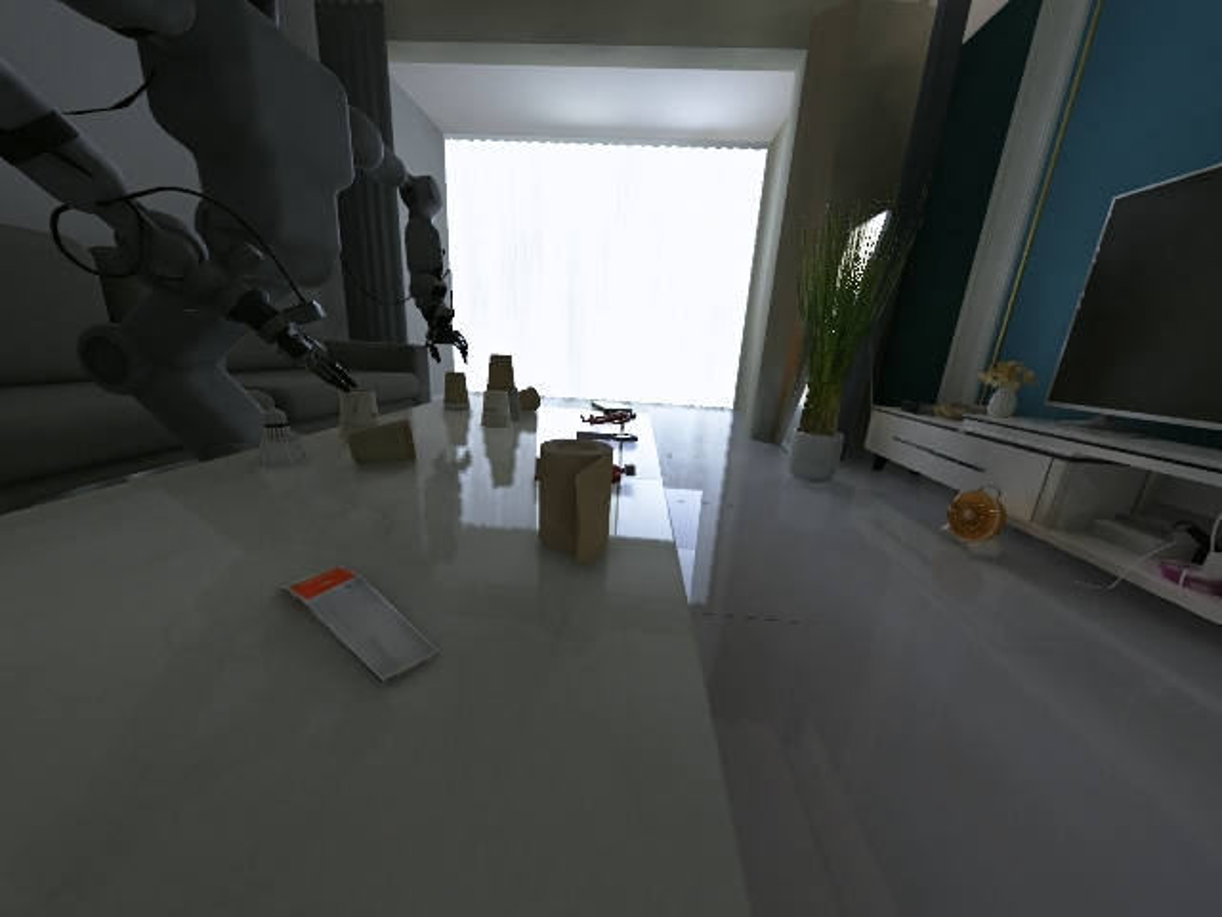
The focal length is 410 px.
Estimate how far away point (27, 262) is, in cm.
122.2
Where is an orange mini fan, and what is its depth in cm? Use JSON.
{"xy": [965, 522], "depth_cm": 151.4}
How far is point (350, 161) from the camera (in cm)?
92.7
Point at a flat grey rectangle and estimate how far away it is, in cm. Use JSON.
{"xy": [352, 625], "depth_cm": 27.8}
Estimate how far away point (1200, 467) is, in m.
1.038
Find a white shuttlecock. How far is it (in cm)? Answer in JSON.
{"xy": [281, 453], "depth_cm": 61.6}
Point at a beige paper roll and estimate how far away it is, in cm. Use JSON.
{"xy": [566, 472], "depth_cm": 38.5}
